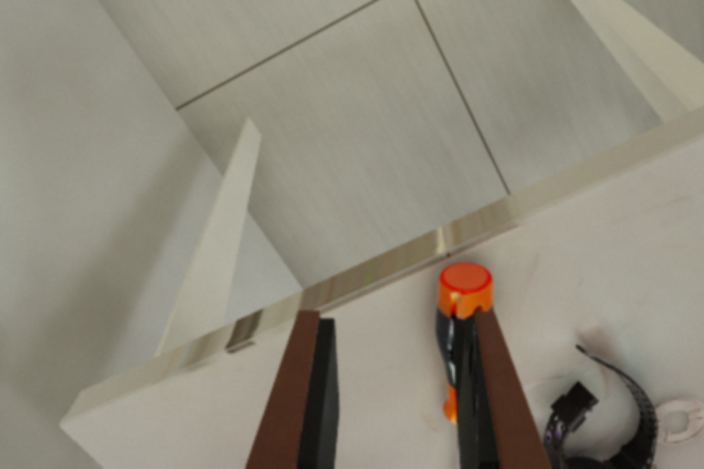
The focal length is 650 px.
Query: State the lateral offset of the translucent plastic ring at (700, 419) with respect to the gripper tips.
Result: right by 20 centimeters
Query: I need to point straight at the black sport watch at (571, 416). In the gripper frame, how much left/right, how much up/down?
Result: right by 11 centimeters and down by 20 centimeters
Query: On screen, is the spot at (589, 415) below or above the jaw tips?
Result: below
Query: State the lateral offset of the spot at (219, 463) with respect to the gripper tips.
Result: left by 12 centimeters
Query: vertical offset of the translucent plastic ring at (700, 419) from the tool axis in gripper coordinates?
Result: down by 23 centimeters
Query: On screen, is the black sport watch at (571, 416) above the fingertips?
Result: no
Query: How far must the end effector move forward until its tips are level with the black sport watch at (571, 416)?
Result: 18 centimeters
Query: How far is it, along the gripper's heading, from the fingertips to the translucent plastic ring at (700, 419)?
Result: 20 centimeters
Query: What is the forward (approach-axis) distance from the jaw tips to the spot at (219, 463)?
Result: 21 centimeters
